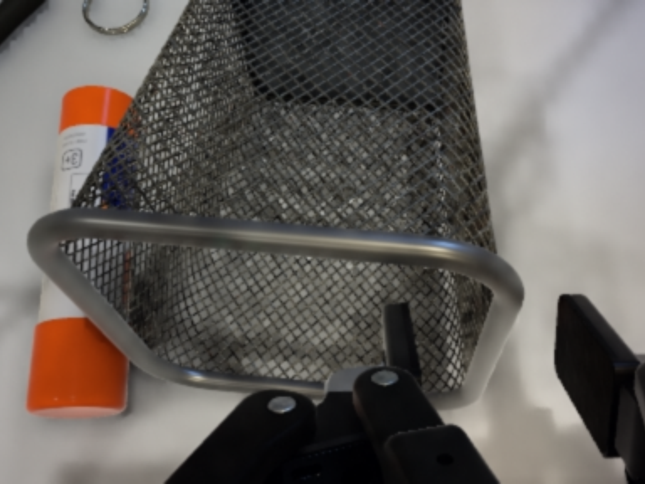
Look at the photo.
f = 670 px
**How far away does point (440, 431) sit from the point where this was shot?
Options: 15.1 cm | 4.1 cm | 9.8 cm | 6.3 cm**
9.8 cm

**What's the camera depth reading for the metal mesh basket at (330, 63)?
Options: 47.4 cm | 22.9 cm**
22.9 cm

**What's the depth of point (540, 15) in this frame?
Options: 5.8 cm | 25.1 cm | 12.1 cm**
25.1 cm

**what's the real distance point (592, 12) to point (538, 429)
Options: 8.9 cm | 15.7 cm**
15.7 cm

